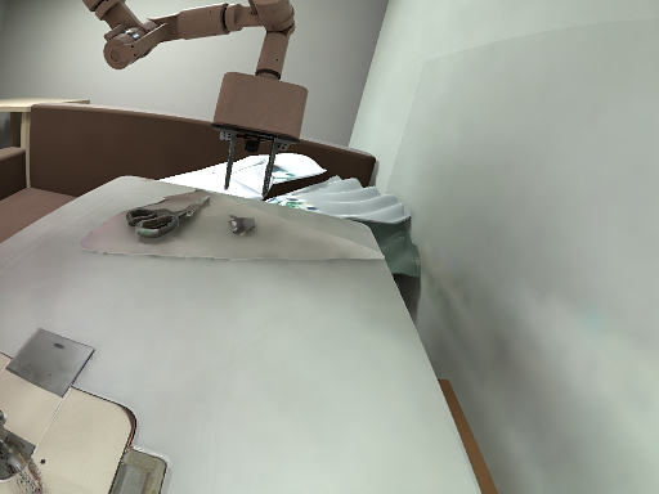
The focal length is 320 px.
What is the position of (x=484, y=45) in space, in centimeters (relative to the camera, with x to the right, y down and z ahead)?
(38.8, -50.4, 63.9)

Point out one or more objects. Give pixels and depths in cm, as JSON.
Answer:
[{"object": "scissors", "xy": [164, 216], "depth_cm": 42.6}]

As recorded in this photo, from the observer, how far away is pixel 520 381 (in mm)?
401

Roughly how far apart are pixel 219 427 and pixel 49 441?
0.399 feet

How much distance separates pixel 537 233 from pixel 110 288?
57.7 cm

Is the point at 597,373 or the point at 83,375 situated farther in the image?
the point at 597,373

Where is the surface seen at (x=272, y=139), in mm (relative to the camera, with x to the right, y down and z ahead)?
(-96, -179, 516)

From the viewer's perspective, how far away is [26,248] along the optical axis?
27.7 cm

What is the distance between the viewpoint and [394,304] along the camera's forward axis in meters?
0.406

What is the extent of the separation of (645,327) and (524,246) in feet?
0.840

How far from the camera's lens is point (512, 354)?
435 millimetres

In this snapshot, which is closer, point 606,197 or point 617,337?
point 617,337

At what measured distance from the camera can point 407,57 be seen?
126.0 cm

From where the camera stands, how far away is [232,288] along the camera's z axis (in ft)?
1.138

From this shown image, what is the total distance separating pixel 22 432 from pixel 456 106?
0.982 metres

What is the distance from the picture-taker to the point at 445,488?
178 mm

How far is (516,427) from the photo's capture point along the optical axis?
1.229 feet

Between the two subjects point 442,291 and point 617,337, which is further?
point 442,291
